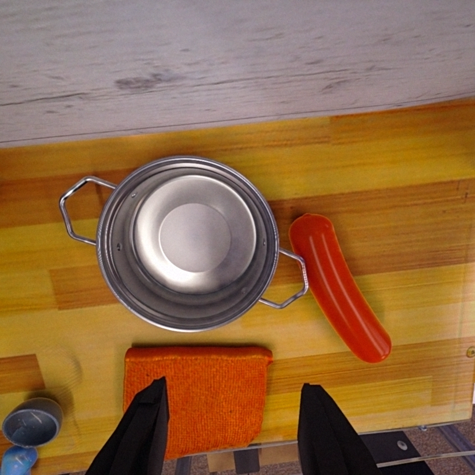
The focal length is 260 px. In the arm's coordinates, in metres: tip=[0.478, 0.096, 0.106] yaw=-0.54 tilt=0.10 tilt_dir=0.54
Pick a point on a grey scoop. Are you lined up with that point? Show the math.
Grey scoop: pixel (28, 426)
Where the gripper would land: (228, 307)
Error right in the picture ≈ -0.147 m
Error up in the picture ≈ -0.088 m
Picture right, in the arm's axes = (cos(yaw), sin(yaw)) = (cos(-0.54), sin(-0.54)) = (0.858, -0.514)
Picture up, in the arm's axes = (-sin(yaw), cos(yaw)) = (0.514, 0.858)
Move = error right × picture right + error up × picture up = -0.147 × (0.858, -0.514) + (-0.088) × (0.514, 0.858) = (-0.171, 0.000) m
Goal = tip + move = (0.478, 0.096) + (-0.171, 0.000) = (0.307, 0.096) m
Length of the move = √((-0.171)² + 0.000²) = 0.171 m
Lined up (within 0.02 m)? 0.171 ≥ 0.02, so no
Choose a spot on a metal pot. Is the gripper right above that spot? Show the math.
Metal pot: pixel (216, 235)
Where the gripper would land: (228, 307)
Error right in the picture ≈ -0.008 m
Error up in the picture ≈ 0.052 m
Picture right, in the arm's axes = (cos(yaw), sin(yaw)) = (cos(-0.54), sin(-0.54)) = (0.858, -0.514)
Picture up, in the arm's axes = (-sin(yaw), cos(yaw)) = (0.514, 0.858)
Move = error right × picture right + error up × picture up = -0.008 × (0.858, -0.514) + 0.052 × (0.514, 0.858) = (0.020, 0.049) m
Goal = tip + move = (0.478, 0.096) + (0.020, 0.049) = (0.498, 0.145) m
Length of the move = √(0.020² + 0.049²) = 0.053 m
Lined up (within 0.02 m)? 0.053 ≥ 0.02, so no
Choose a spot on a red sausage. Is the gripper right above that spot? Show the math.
Red sausage: pixel (319, 248)
Where the gripper would land: (228, 307)
Error right in the picture ≈ 0.051 m
Error up in the picture ≈ 0.049 m
Picture right, in the arm's axes = (cos(yaw), sin(yaw)) = (cos(-0.54), sin(-0.54)) = (0.858, -0.514)
Picture up, in the arm's axes = (-sin(yaw), cos(yaw)) = (0.514, 0.858)
Move = error right × picture right + error up × picture up = 0.051 × (0.858, -0.514) + 0.049 × (0.514, 0.858) = (0.069, 0.016) m
Goal = tip + move = (0.478, 0.096) + (0.069, 0.016) = (0.547, 0.112) m
Length of the move = √(0.069² + 0.016²) = 0.071 m
Lined up (within 0.02 m)? 0.071 ≥ 0.02, so no
